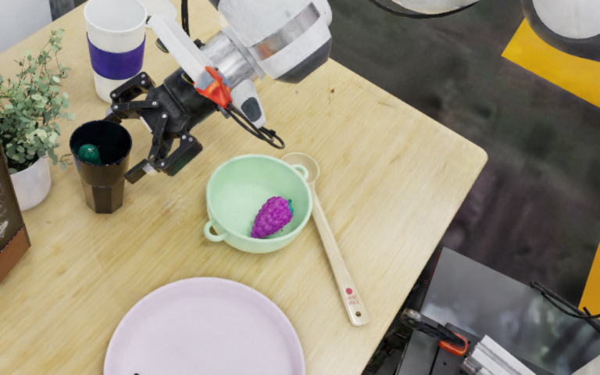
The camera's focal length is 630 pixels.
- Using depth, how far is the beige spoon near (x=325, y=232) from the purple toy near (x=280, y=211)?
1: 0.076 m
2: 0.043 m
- 1: 0.076 m
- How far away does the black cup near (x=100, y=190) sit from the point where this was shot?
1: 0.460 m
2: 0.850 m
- 2: 0.850 m
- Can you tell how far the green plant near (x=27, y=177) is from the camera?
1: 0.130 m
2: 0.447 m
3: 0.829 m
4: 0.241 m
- 3: 0.829 m
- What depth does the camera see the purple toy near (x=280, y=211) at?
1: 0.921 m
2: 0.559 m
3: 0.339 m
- 1: 0.921 m
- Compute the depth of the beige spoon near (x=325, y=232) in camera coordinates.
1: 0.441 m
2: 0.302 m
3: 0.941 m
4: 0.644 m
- 3: 0.941 m
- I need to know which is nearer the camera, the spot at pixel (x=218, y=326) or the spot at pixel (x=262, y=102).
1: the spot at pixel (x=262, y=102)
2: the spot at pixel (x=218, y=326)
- 2: the spot at pixel (x=218, y=326)
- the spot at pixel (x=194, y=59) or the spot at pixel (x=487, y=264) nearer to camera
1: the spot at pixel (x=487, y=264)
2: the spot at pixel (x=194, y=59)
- 2: the spot at pixel (x=194, y=59)
